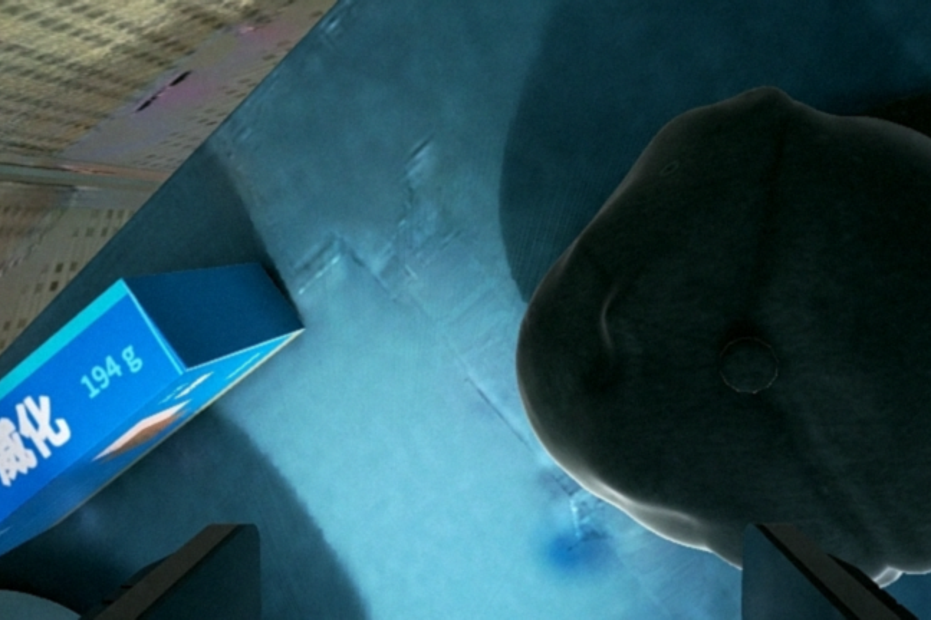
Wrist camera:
fingertip aim correction toward point [816, 279] (cm) = 8.2 to the right and 5.2 up
point [698, 537] horizontal offset from tool tip (cm) = 6.1 to the right
